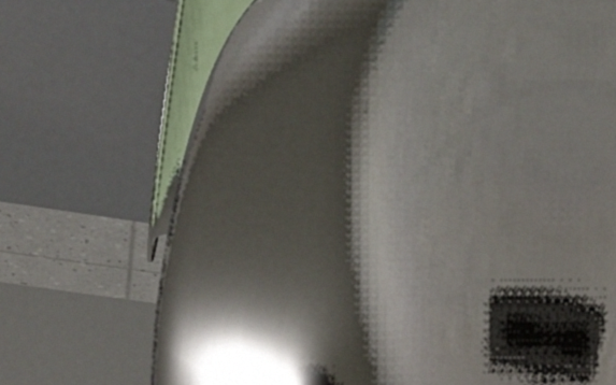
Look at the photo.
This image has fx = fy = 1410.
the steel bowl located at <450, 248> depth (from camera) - 110 mm
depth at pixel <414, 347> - 110 mm
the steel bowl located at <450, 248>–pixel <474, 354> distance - 8 mm
